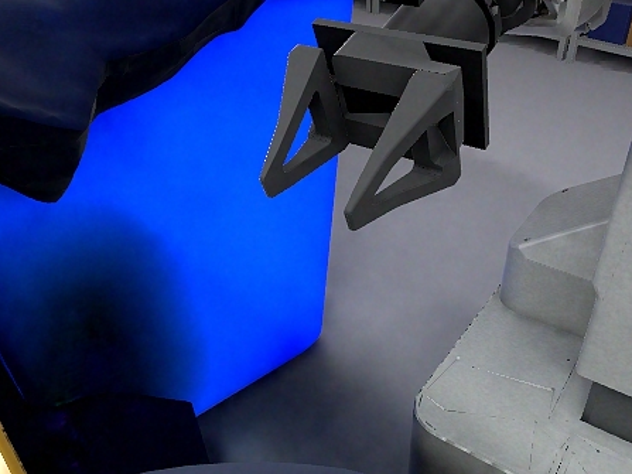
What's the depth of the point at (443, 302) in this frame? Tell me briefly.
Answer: The z-distance from the camera to the point at (443, 302) is 1302 mm.
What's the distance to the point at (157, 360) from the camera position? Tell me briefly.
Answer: From where the picture was taken, the point at (157, 360) is about 903 mm away.
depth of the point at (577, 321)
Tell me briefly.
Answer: The estimated depth of the point at (577, 321) from the camera is 845 mm.
